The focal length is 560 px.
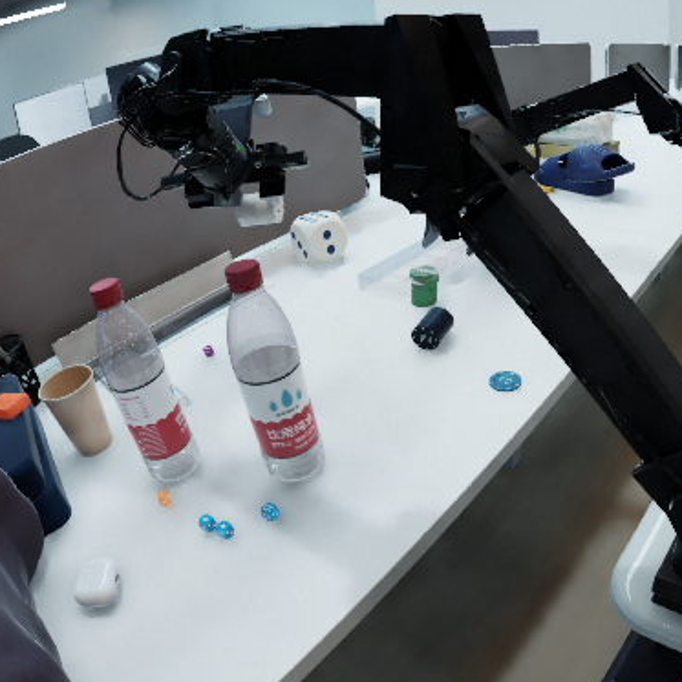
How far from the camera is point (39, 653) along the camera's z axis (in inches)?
11.52

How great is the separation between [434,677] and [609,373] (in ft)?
3.247

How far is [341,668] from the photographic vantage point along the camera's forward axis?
3.517 ft

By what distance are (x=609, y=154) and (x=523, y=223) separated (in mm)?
1035

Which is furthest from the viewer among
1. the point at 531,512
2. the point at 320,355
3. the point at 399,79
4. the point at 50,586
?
the point at 531,512

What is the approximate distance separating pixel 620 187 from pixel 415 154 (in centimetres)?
115.4

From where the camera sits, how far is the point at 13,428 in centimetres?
56.6

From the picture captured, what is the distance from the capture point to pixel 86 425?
0.621m

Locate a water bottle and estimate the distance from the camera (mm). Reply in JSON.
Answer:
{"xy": [249, 319], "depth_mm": 462}

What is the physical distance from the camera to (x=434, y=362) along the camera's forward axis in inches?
27.10

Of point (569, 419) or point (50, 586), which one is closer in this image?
point (50, 586)

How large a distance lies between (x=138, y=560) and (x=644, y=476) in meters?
0.448

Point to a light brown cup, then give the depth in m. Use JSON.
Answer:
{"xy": [64, 403], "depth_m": 0.596}

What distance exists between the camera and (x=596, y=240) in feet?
3.098

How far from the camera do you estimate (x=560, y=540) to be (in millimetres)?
1242

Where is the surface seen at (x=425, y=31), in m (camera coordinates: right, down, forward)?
(0.039, -0.165, 0.264)

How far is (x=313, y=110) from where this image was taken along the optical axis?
1108 millimetres

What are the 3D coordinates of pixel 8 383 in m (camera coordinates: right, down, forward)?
(-0.453, 0.052, 0.666)

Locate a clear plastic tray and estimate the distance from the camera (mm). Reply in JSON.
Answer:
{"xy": [412, 269], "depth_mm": 797}

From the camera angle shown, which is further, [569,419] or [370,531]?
[569,419]
